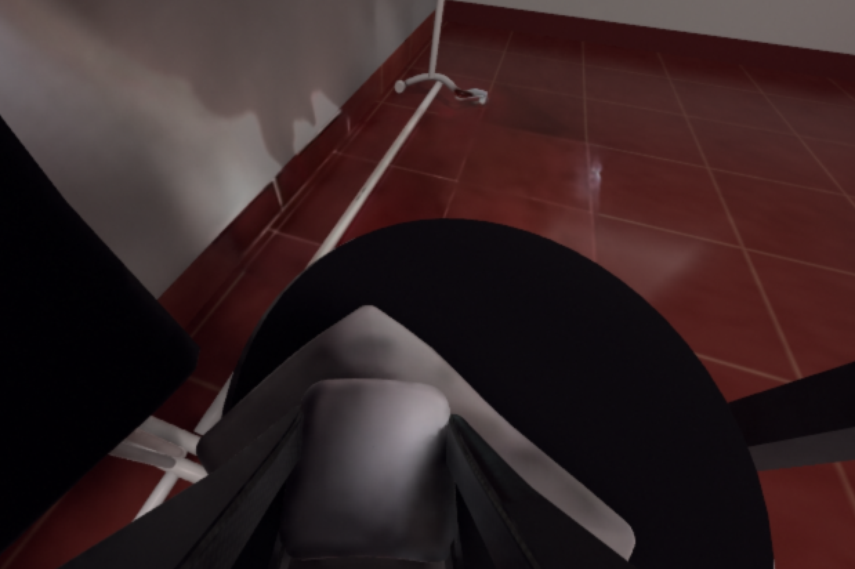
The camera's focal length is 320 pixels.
1. How much should the hand move up or down, in its own frame, to line up with the white rack at (145, 442)?
23.3cm down
2. Figure out whether the white rack at (145, 442) lies left or right of the hand.
left
3. Determine if the end effector, advanced 10cm along its pointing direction, would still be short of the white rack at (145, 442). Return a boolean.
true
